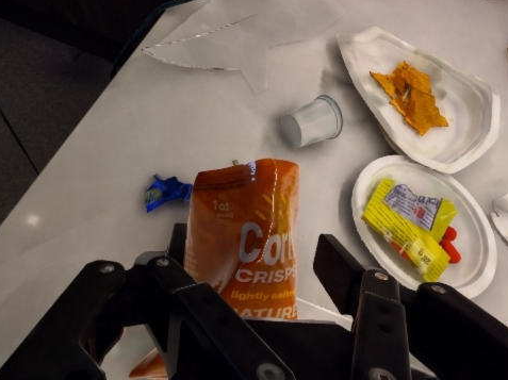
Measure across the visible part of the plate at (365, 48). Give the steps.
True span ≈ 18.6 cm
Opposite edges: (347, 69), (494, 142)
Span in the image = √((494 - 347)² + (142 - 69)²) = 164 px
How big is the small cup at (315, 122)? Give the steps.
True span ≈ 6.2 cm
Opposite edges: (284, 138), (340, 110)
Span in the image = √((340 - 284)² + (138 - 110)²) = 63 px
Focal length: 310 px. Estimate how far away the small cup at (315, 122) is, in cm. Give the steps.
Depth = focal length · true span / span in the image = 310 · 6.2 / 63 = 30.5 cm
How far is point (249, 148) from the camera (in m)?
0.331
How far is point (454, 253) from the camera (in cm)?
30.3
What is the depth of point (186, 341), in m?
0.093
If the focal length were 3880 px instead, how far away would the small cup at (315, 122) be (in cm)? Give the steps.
Depth = focal length · true span / span in the image = 3880 · 6.2 / 63 = 381.8 cm
